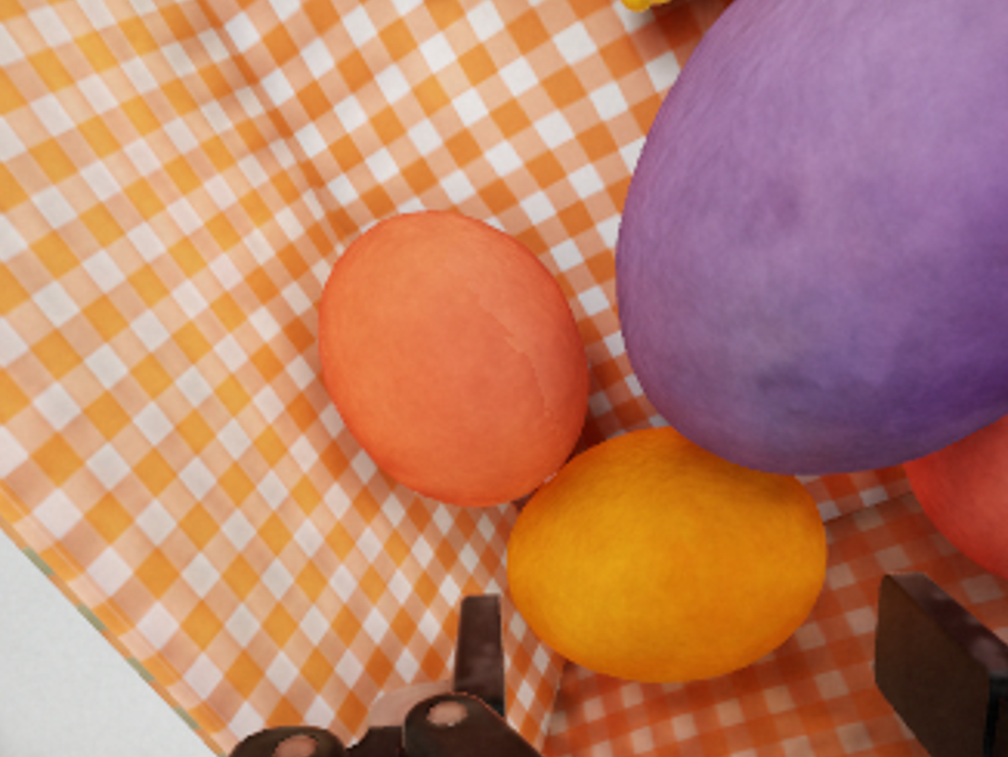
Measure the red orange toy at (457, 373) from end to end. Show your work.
Physical size: about 5.0 cm
Edge pixels: (404, 213), (500, 502)
Size in the image = sqrt((500 - 404)^2 + (502 - 213)^2) = 305 px
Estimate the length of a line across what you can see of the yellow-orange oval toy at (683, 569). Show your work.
Physical size: about 5.4 cm
Edge pixels: (526, 505), (803, 619)
Size in the image = sqrt((803 - 526)^2 + (619 - 505)^2) = 300 px
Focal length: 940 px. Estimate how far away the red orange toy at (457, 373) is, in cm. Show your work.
Depth = focal length * physical size / size in the image = 940 * 5.0 / 305 = 15.4 cm
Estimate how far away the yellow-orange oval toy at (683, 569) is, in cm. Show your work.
Depth = focal length * physical size / size in the image = 940 * 5.4 / 300 = 16.9 cm
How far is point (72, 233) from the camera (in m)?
0.138
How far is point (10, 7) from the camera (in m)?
0.137
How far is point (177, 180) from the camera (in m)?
0.156
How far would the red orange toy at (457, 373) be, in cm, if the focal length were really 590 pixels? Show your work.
Depth = focal length * physical size / size in the image = 590 * 5.0 / 305 = 9.7 cm
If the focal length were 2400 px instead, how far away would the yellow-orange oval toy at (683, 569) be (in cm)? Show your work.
Depth = focal length * physical size / size in the image = 2400 * 5.4 / 300 = 43.2 cm
